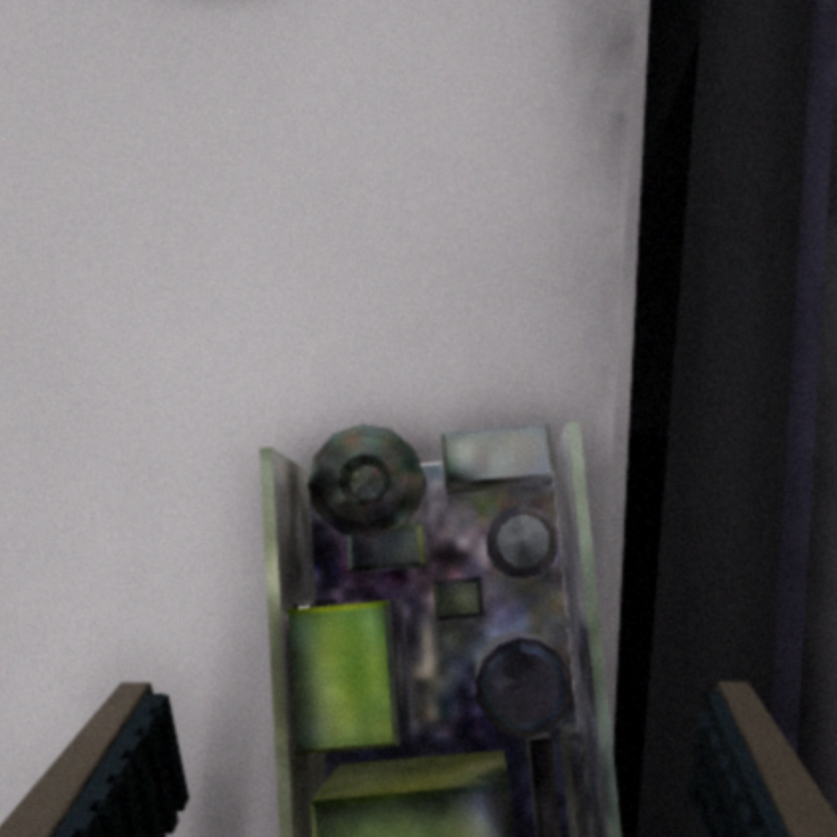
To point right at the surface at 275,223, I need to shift 3.5 cm to the left and 6.7 cm up.
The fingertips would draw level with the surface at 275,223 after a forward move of 6.6 cm.
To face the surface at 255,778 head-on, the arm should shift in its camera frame down.
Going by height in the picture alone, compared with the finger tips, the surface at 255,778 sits lower.
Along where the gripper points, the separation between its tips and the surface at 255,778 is 1.2 cm.
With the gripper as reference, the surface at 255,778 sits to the left.
